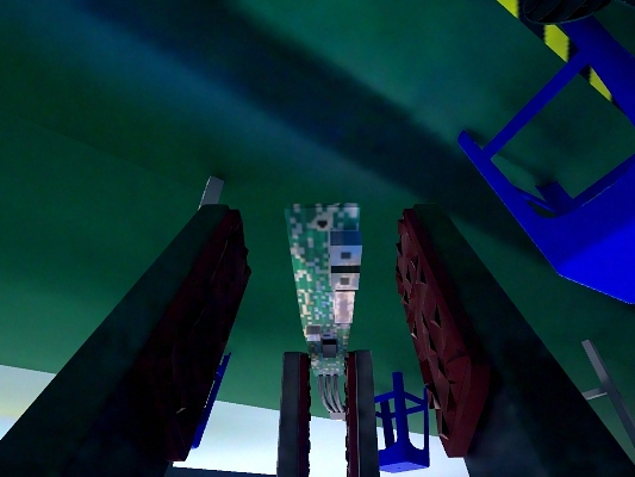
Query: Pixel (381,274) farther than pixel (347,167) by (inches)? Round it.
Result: 15 inches.
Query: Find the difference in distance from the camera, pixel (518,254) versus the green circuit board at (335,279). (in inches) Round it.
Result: 48 inches.
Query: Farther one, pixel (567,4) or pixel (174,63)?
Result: Pixel (174,63).
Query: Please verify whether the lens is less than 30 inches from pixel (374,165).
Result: No.
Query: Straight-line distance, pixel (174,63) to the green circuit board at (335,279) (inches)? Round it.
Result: 35 inches.
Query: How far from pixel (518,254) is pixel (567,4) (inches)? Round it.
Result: 36 inches.
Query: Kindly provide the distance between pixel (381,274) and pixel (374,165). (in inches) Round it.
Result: 21 inches.
